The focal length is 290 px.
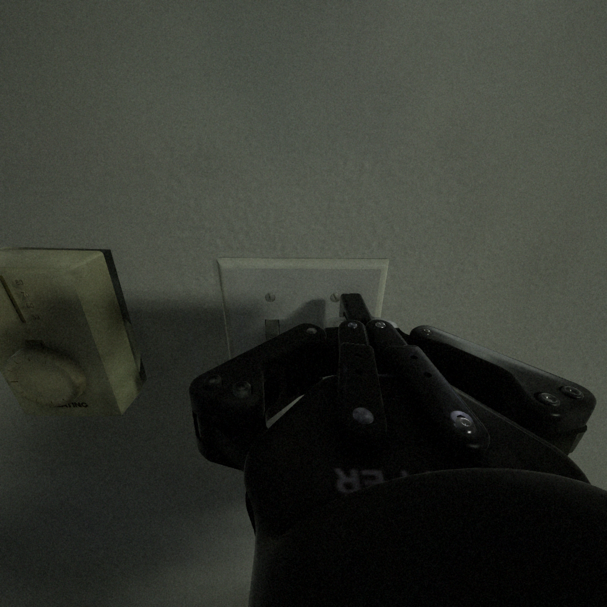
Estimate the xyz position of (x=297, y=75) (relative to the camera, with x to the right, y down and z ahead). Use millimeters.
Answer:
(-3, -118, 150)

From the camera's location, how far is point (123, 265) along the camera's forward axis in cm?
19.7

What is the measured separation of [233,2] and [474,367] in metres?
0.195

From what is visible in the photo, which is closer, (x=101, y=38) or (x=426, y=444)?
(x=426, y=444)

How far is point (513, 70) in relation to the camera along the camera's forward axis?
0.150 meters

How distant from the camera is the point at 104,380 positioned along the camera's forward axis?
7.56 inches

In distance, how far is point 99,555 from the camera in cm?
38.5

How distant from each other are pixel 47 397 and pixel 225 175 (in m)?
0.182

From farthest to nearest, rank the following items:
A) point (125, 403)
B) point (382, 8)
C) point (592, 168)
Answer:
point (125, 403), point (592, 168), point (382, 8)

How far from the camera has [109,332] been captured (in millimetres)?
192

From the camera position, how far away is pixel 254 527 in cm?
7.0

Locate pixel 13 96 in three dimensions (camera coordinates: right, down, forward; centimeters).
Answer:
(-15.4, -11.0, 15.4)

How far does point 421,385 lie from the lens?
3.38 inches

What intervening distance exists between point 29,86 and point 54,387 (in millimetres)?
171

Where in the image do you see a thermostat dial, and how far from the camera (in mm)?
(26, 373), 178 mm

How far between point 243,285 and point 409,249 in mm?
115

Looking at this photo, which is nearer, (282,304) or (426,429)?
(426,429)

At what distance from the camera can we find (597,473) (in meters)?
0.307
